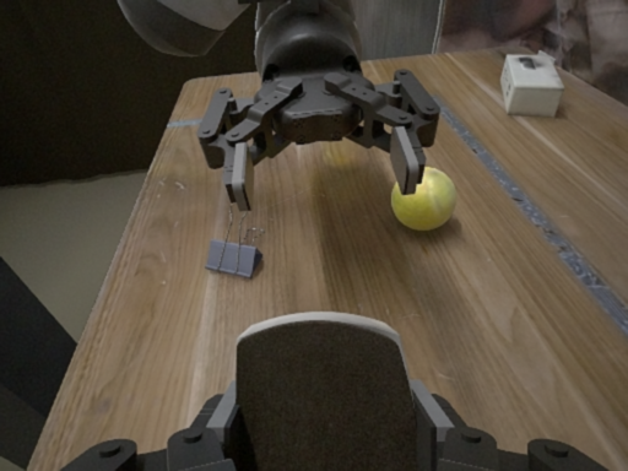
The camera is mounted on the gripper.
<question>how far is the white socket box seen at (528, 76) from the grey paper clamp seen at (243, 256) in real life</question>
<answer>Around 52.1 centimetres.</answer>
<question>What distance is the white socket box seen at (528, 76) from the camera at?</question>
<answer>The camera is 58.9 centimetres from the white socket box seen at (528, 76).</answer>
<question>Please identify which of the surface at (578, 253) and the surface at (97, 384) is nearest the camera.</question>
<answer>Should be the surface at (97, 384).</answer>
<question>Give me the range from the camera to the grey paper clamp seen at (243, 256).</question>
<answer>38.3 centimetres or so.</answer>
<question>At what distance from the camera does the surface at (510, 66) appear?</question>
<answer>Around 62.4 centimetres.</answer>
